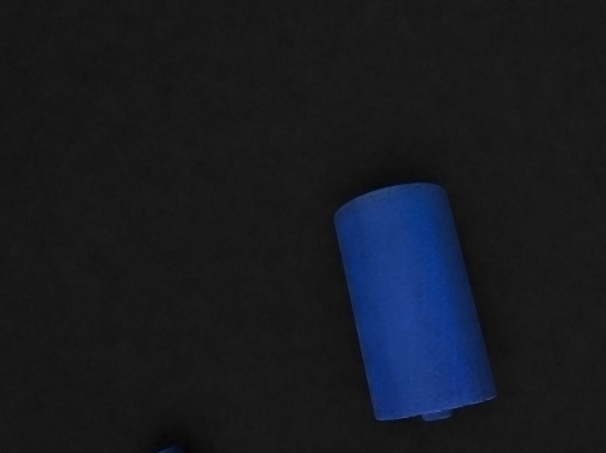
To fit around the large blue cylinder at (398, 294), the fingers should spread 3 centimetres.
The true length of the large blue cylinder at (398, 294), not its pixel size, is 6 centimetres.
The estimated depth of the large blue cylinder at (398, 294) from the camera is 14 centimetres.
